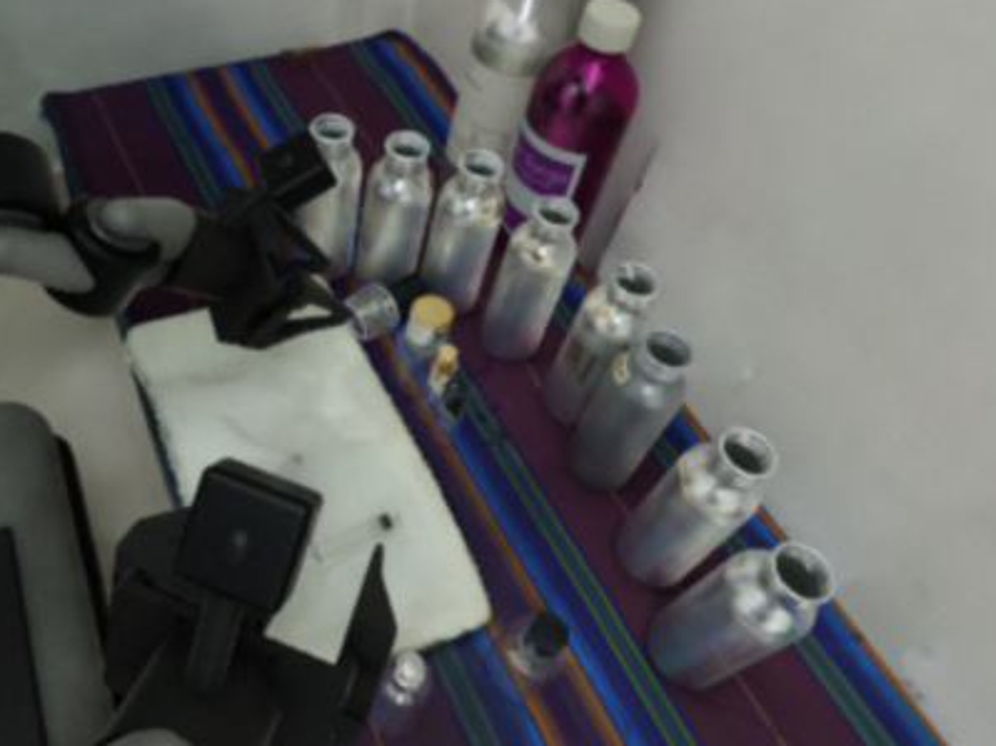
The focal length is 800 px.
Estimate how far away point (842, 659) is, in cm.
55.7
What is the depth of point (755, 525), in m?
0.62
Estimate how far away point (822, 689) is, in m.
0.54
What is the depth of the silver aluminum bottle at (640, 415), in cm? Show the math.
True span ≈ 5.2 cm
Edge pixels: (599, 388), (663, 431)
Span in pixels = √((663 - 599)² + (431 - 388)²) = 77 px
Depth = focal length × true span / span in pixels = 800 × 5.2 / 77 = 54.0 cm
